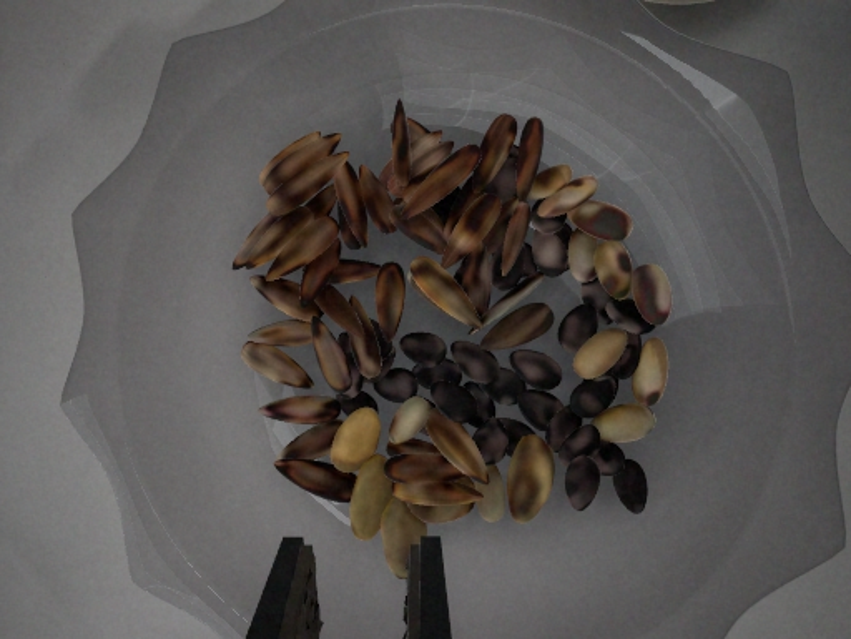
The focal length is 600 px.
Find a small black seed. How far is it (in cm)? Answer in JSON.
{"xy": [629, 483], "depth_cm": 15.7}
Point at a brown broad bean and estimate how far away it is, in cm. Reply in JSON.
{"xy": [532, 476], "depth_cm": 16.4}
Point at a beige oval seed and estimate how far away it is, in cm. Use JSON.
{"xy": [584, 262], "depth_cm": 15.9}
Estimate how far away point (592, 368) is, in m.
0.16
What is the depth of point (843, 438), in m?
0.16
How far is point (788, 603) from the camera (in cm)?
17.0
